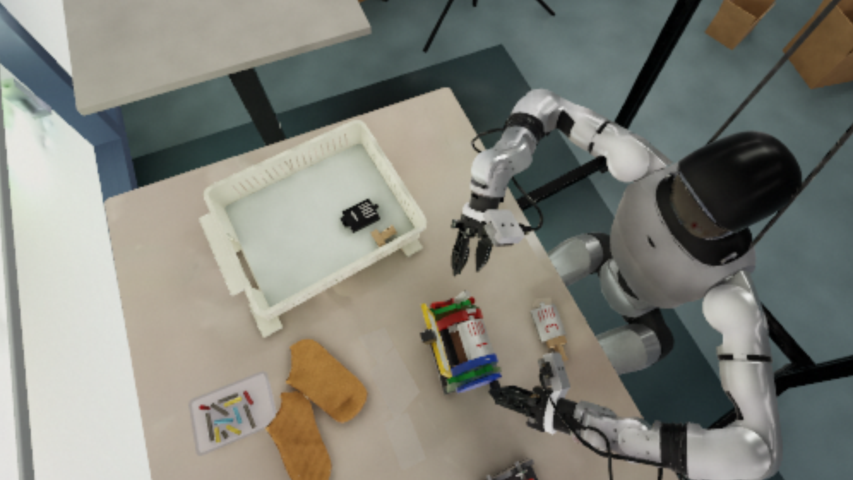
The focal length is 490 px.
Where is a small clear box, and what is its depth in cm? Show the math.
Position in the image: (264, 412)
Edge pixels: (221, 387), (241, 438)
Size in pixels = √((241 - 221)² + (438 - 387)²) = 55 px
Real size ≈ 9.2 cm
Depth = focal length × real size / size in pixels = 490 × 9.2 / 55 = 82.0 cm
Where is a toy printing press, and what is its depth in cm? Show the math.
Position in the image: (442, 316)
Edge pixels: (443, 301), (473, 389)
Size in pixels = √((473 - 443)² + (389 - 301)²) = 93 px
Real size ≈ 14.8 cm
Depth = focal length × real size / size in pixels = 490 × 14.8 / 93 = 78.0 cm
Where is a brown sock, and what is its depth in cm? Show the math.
Position in the image: (309, 463)
Edge pixels: (279, 451), (320, 437)
Size in pixels = √((320 - 279)² + (451 - 437)²) = 43 px
Real size ≈ 7.0 cm
Depth = focal length × real size / size in pixels = 490 × 7.0 / 43 = 79.8 cm
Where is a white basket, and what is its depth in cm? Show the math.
Position in the image: (302, 218)
Edge pixels: (221, 270), (395, 172)
Size in pixels = √((395 - 221)² + (270 - 172)²) = 200 px
Real size ≈ 35.9 cm
Depth = focal length × real size / size in pixels = 490 × 35.9 / 200 = 88.0 cm
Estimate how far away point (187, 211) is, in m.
1.01
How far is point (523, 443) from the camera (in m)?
0.85
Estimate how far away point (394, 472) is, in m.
0.82
